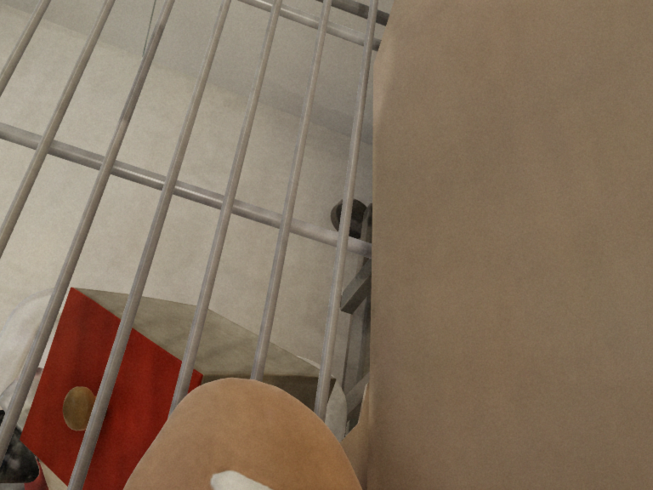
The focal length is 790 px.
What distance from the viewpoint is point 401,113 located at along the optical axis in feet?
0.928

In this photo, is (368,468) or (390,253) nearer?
(368,468)

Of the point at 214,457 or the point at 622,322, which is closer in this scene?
the point at 214,457

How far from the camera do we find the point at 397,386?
22.4cm

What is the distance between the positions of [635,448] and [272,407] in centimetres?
7.8

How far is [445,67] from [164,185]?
106 millimetres

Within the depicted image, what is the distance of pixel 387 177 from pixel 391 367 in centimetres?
7.2

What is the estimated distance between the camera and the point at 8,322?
2.106ft

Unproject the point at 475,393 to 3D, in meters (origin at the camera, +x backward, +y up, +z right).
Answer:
(-0.204, -0.038, 0.038)

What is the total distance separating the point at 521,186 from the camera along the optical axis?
227 mm

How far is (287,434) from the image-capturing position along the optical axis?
175 millimetres

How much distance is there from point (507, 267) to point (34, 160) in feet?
0.466

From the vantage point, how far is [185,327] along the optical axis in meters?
0.422

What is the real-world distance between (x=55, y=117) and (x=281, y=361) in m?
0.214

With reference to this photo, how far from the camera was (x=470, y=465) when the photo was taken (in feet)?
0.640

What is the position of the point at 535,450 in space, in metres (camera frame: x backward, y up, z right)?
(-0.184, -0.047, 0.048)

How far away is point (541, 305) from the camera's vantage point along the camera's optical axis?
20.3cm

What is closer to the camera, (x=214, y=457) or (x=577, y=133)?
(x=214, y=457)

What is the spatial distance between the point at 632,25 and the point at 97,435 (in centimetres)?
18.3

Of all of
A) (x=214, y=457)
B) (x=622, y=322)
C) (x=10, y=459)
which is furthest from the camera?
(x=10, y=459)

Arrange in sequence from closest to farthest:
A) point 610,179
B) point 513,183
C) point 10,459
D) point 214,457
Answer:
1. point 214,457
2. point 610,179
3. point 513,183
4. point 10,459

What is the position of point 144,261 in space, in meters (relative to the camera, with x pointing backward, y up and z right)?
(-0.230, -0.005, -0.054)

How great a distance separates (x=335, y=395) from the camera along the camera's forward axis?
0.712 m
